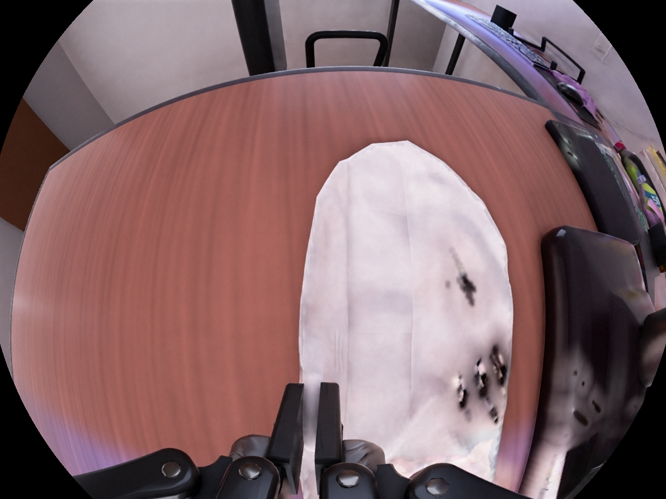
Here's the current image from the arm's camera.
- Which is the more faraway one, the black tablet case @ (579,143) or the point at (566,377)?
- the black tablet case @ (579,143)
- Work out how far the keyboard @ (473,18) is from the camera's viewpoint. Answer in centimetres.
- roughly 52.2 cm
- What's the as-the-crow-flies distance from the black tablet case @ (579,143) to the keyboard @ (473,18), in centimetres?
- roughly 82.9 cm
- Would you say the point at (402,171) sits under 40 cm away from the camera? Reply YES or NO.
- YES
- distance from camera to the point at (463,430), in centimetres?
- roughly 12.5 cm
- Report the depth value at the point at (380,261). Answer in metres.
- roughly 0.163 m
